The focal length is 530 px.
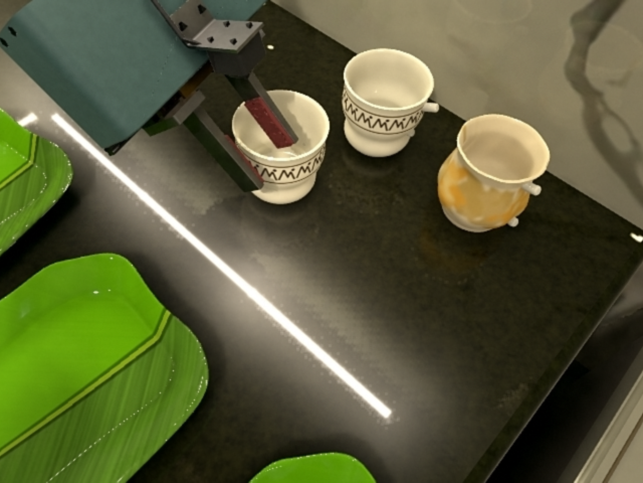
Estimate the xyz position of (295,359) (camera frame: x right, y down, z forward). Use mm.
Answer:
(-17, 77, 348)

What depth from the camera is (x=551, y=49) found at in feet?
1.263

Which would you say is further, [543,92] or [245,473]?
[543,92]

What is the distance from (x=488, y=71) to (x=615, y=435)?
27.6 cm

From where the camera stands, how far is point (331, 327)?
36.2 cm

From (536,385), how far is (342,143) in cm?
23.7

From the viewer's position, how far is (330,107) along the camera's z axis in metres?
0.475

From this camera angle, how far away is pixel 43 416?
0.312 m

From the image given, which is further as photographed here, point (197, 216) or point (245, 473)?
point (197, 216)

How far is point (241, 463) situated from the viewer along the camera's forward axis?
311 mm

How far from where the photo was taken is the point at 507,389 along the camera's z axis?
348mm

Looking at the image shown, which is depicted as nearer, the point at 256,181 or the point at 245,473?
the point at 245,473

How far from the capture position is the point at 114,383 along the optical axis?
325 mm

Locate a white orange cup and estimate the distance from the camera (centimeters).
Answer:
(475,199), 37.4 centimeters

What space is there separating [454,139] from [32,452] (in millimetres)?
387

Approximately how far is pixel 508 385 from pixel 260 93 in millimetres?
249

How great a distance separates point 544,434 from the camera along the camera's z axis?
500mm

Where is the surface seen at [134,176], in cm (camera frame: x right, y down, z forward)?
(-14.9, -5.2, 41.8)
